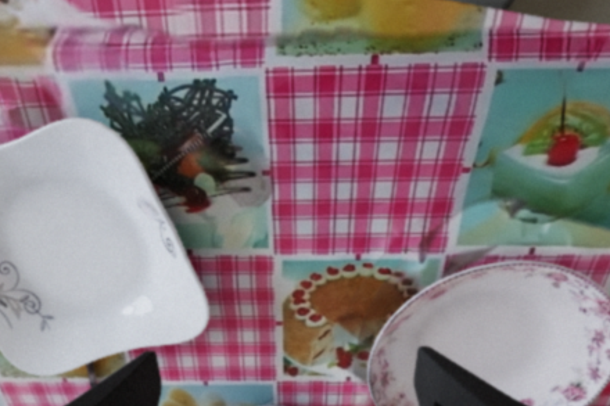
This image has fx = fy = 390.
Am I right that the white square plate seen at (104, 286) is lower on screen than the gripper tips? no
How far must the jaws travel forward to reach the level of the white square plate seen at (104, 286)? 162 millimeters
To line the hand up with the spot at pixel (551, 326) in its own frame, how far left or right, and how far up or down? right by 205 millimeters / down by 103 millimeters
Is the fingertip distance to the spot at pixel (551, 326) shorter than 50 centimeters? yes
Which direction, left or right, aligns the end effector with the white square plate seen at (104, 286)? left
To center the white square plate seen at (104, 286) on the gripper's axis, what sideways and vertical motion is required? left by 133 millimeters / down by 74 millimeters
